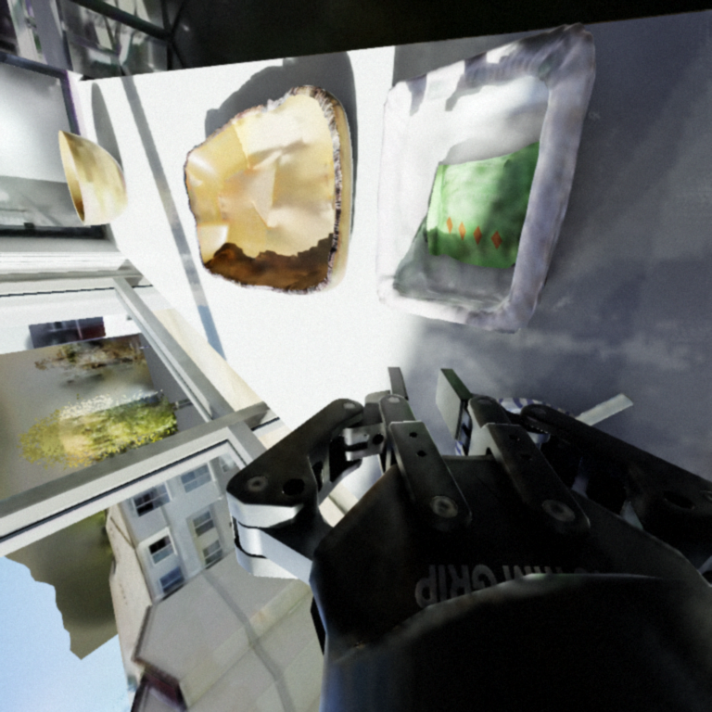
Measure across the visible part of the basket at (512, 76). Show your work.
Real span ≈ 15.3 cm
Opposite edges: (382, 144), (571, 184)
Apparent span = √((571 - 382)² + (184 - 144)²) = 193 px
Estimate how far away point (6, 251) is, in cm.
122.8
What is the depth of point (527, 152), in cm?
24.0
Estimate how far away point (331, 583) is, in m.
0.059
